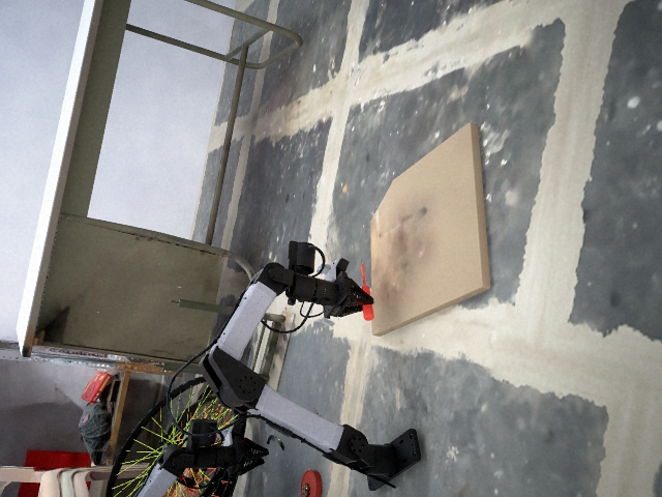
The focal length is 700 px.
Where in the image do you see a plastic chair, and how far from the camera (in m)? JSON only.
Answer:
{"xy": [50, 484], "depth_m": 2.562}

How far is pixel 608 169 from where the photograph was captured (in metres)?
1.14

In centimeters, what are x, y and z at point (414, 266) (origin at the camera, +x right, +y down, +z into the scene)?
(18.6, 4.0, 155.6)

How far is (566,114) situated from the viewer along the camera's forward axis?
1.25 meters

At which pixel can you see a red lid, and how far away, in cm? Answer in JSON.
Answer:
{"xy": [317, 488], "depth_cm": 178.1}

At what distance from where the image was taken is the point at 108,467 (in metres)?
2.72

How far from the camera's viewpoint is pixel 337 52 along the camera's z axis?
2.25 metres

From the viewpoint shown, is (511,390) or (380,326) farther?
(380,326)

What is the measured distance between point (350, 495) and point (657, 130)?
107.2 cm

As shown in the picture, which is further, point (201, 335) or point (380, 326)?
point (201, 335)

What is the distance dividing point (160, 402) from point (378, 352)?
3.846 feet

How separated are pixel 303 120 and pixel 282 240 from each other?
0.42m

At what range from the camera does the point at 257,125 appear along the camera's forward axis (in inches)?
112.62

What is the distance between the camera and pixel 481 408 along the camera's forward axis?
4.274ft

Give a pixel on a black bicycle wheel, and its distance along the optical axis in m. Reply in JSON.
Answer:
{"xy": [134, 435], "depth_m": 2.503}

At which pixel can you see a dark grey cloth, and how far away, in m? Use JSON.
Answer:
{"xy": [96, 427], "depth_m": 2.955}

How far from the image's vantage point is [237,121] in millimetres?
3131

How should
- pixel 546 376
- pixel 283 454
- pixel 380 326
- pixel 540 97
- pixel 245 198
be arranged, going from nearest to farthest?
1. pixel 546 376
2. pixel 540 97
3. pixel 380 326
4. pixel 283 454
5. pixel 245 198

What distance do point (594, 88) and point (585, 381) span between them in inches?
19.58

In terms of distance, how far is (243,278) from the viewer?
265.0 centimetres

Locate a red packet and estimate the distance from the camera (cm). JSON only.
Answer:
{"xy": [99, 386], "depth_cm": 300.0}

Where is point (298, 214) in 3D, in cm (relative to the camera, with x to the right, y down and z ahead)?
(-10.7, -11.0, 228.2)

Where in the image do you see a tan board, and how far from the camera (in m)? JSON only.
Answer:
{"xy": [438, 255], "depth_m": 1.481}
